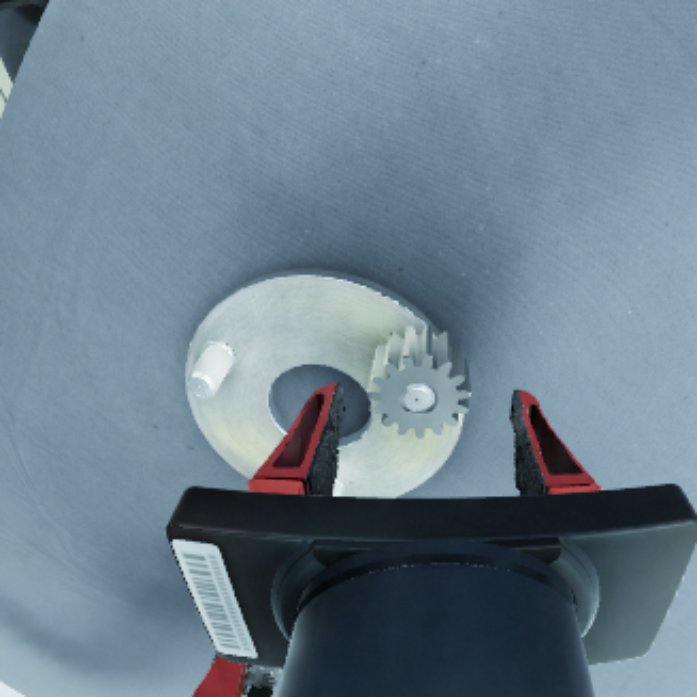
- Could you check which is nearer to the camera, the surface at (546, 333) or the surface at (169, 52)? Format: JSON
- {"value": "surface at (169, 52)"}
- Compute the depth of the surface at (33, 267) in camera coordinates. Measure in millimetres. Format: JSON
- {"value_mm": 250}
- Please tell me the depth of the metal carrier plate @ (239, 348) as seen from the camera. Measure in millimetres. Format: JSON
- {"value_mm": 245}
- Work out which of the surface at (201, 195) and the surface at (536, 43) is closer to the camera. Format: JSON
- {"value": "surface at (536, 43)"}
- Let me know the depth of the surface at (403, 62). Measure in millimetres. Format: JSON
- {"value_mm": 179}
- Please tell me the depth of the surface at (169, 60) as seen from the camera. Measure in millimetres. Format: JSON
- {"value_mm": 190}
